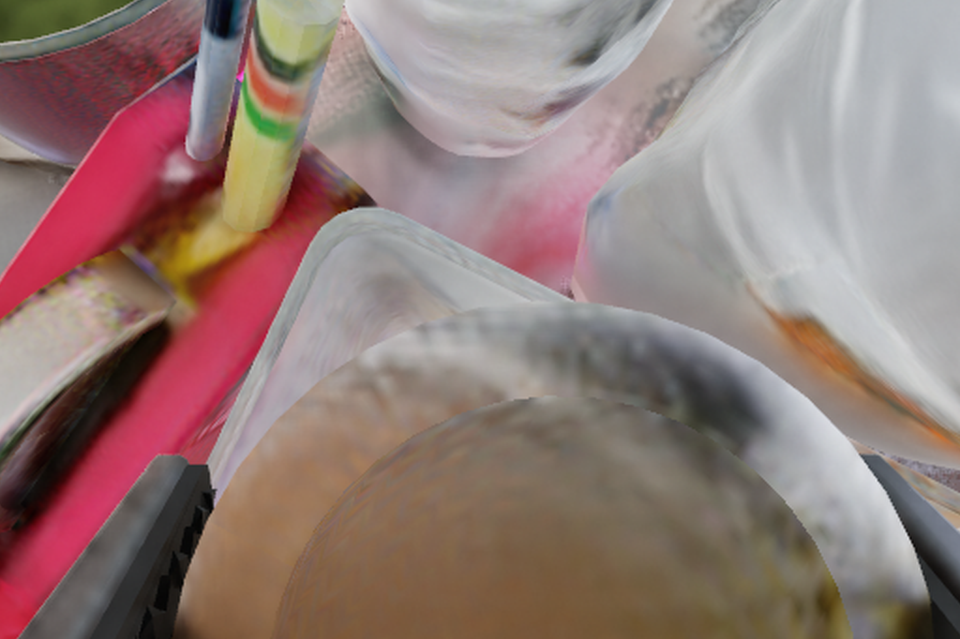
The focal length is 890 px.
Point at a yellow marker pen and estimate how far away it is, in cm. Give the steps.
Location: (257, 195)
Edge pixels: (225, 174), (288, 192)
Apparent size = √((288 − 225)² + (192 − 174)²) = 66 px
Physical size ≈ 1.5 cm
Depth = focal length × physical size / apparent size = 890 × 1.5 / 66 = 20.2 cm
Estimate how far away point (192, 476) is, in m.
0.093
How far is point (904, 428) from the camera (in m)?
0.214
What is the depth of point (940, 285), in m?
0.166
